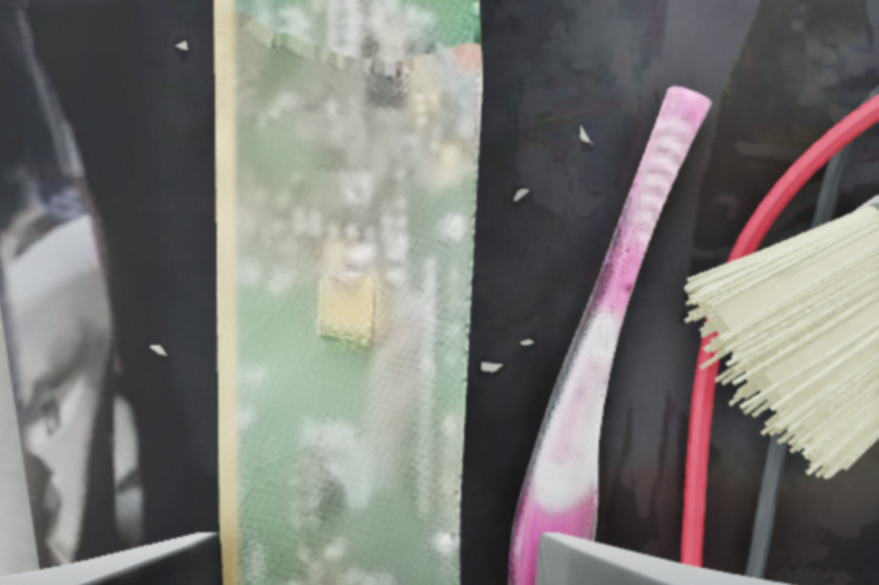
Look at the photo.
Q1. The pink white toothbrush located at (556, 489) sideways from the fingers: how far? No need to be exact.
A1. 4 cm right.

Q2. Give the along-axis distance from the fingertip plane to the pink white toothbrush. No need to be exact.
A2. About 6 cm.

